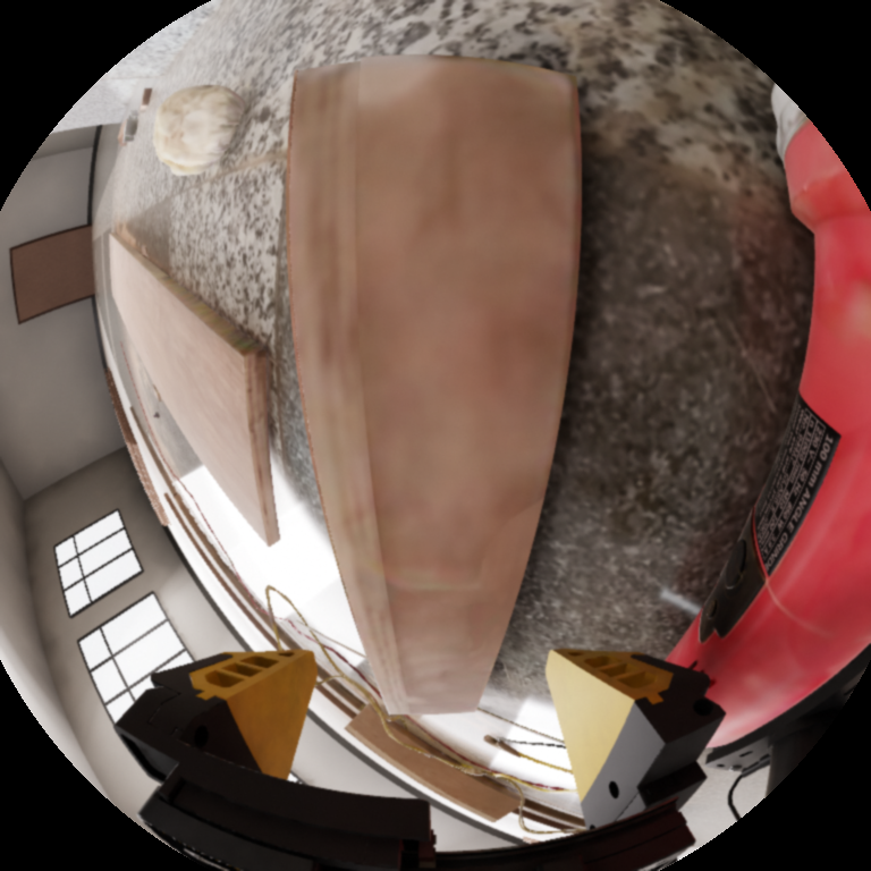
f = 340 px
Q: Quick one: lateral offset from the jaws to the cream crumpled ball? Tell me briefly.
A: Approximately 17.3 centimeters left.
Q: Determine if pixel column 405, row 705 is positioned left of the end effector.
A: Yes
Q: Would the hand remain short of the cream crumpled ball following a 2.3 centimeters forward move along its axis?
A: Yes
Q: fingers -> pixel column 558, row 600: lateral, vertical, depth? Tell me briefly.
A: 6.9 centimeters right, 0.2 centimeters up and 5.1 centimeters forward in the gripper frame.
